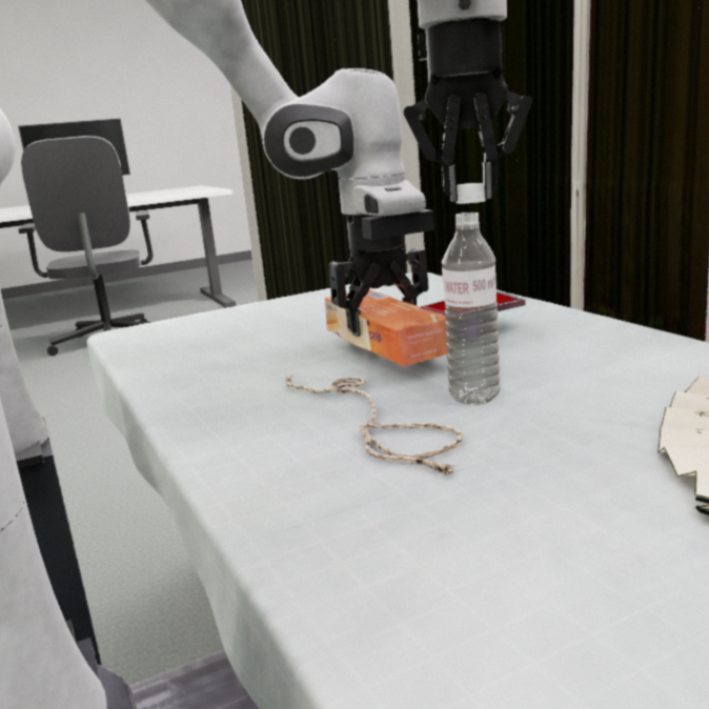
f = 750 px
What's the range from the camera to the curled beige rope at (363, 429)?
about 783 mm

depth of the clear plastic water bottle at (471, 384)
about 833 mm

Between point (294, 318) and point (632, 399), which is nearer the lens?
point (632, 399)

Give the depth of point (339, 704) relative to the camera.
about 430 mm

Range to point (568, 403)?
about 830 mm

